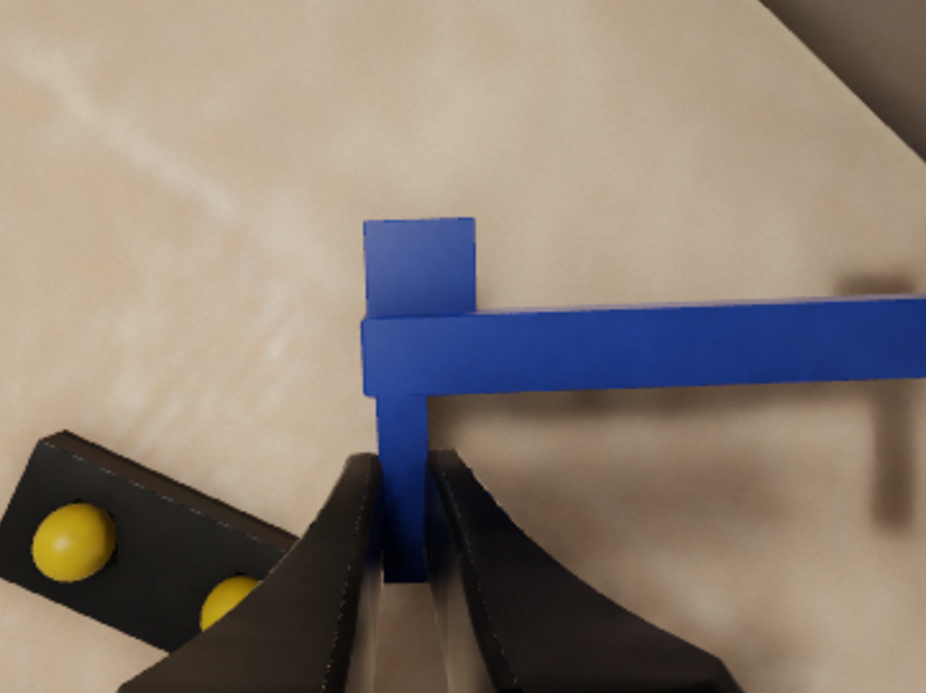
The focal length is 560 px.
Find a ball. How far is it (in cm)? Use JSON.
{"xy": [57, 543], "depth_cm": 13.0}
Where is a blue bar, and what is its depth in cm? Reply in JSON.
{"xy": [413, 267], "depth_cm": 11.2}
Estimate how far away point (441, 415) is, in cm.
15.5
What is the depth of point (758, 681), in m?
0.158
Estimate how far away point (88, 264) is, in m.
0.152
